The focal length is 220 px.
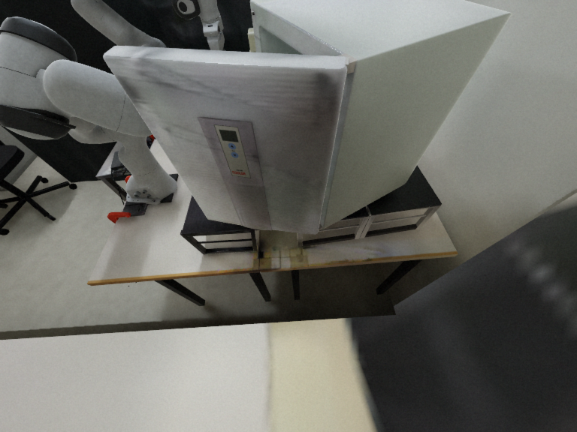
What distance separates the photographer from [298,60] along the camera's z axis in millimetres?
282

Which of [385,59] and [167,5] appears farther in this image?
[167,5]

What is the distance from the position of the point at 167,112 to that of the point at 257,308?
51.42 inches

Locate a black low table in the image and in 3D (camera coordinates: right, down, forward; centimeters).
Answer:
(198,218), at (-30.0, 0.9, 72.8)

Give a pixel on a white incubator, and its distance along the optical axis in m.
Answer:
(270, 134), 0.359 m

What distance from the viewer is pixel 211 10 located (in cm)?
91.8

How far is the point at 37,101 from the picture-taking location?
0.410 meters

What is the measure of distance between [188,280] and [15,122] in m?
1.311

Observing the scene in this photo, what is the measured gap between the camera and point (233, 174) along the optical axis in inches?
18.03

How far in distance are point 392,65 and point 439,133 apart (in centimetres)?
71.0

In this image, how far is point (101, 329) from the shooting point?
1388 mm

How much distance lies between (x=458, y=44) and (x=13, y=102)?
2.584 feet

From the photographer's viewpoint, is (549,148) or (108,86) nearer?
(108,86)

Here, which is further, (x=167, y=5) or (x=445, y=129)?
(x=167, y=5)

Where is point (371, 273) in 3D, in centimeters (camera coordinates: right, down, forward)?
(57.4, 39.7, 150.4)

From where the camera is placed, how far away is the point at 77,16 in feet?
3.665

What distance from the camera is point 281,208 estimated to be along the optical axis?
1.764 feet

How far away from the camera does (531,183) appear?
545mm

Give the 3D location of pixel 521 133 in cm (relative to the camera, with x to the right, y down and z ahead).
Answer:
(59.9, -21.4, 56.1)
